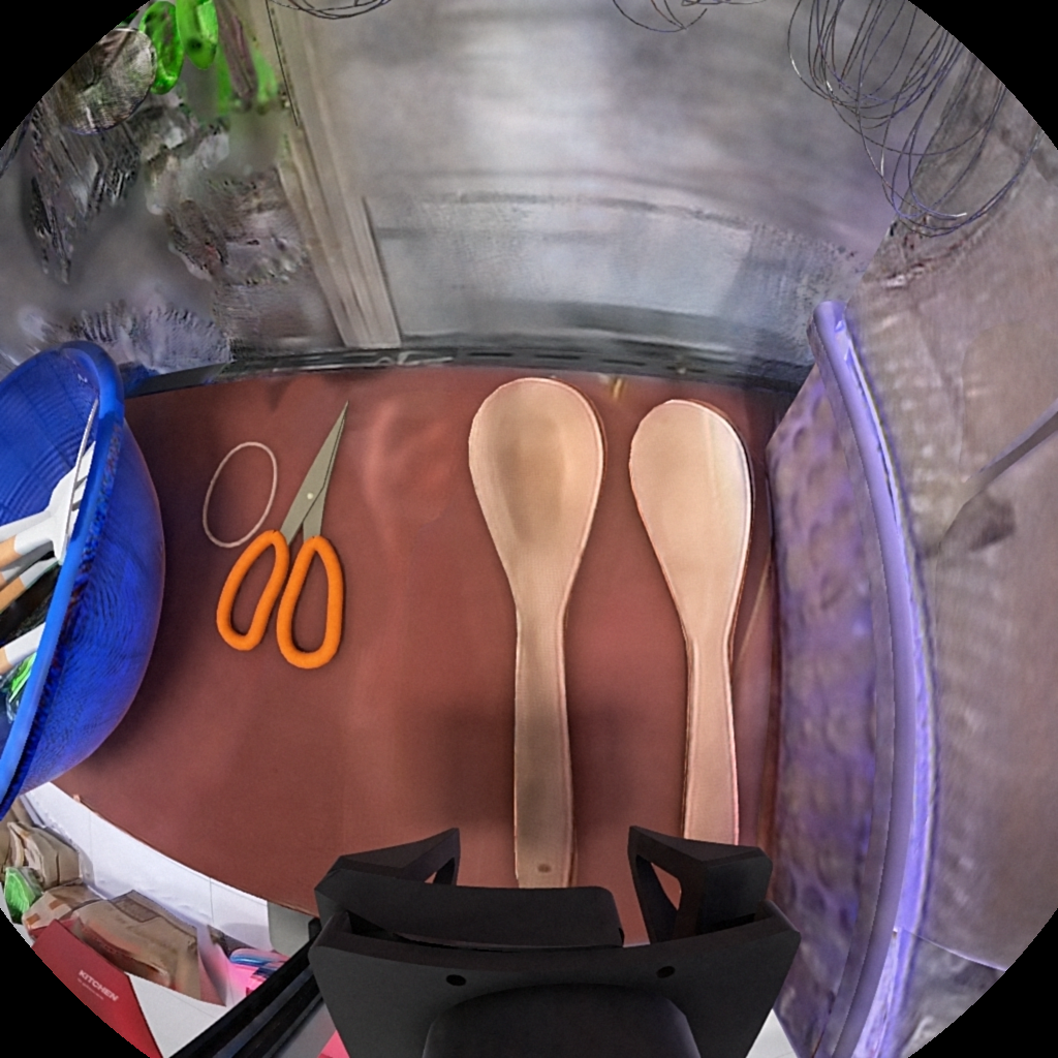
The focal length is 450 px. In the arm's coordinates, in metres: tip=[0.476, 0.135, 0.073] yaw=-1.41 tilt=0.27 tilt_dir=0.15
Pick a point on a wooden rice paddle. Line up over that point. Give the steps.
Wooden rice paddle: pixel (542, 490)
Going straight down, the gripper lands at: (541, 817)
Offset right in the picture ≈ 0.003 m
Offset up in the picture ≈ 0.186 m
Picture right, in the arm's axes = (cos(yaw), sin(yaw)) = (cos(-1.41), sin(-1.41)) = (0.160, -0.987)
Picture up, in the arm's axes = (-sin(yaw), cos(yaw)) = (0.987, 0.160)
Move = offset right · picture right + offset up · picture up = 0.003 · (0.160, -0.987) + 0.186 · (0.987, 0.160) = (0.184, 0.027) m
Goal = tip + move = (0.476, 0.135) + (0.184, 0.027) = (0.660, 0.162) m
Distance to move = √(0.184² + 0.027²) = 0.186 m
Lined up before the move (within 0.02 m)? 0.186 ≥ 0.02, so no
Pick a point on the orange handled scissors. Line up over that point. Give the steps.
Orange handled scissors: pixel (311, 495)
Going straight down, the gripper lands at: (541, 817)
Offset right in the picture ≈ -0.148 m
Offset up in the picture ≈ 0.184 m
Picture right, in the arm's axes = (cos(yaw), sin(yaw)) = (cos(-1.41), sin(-1.41)) = (0.160, -0.987)
Picture up, in the arm's axes = (-sin(yaw), cos(yaw)) = (0.987, 0.160)
Move = offset right · picture right + offset up · picture up = -0.148 · (0.160, -0.987) + 0.184 · (0.987, 0.160) = (0.158, 0.176) m
Goal = tip + move = (0.476, 0.135) + (0.158, 0.176) = (0.634, 0.311) m
Distance to move = √(0.158² + 0.176²) = 0.237 m
Lined up before the move (within 0.02 m)? 0.237 ≥ 0.02, so no
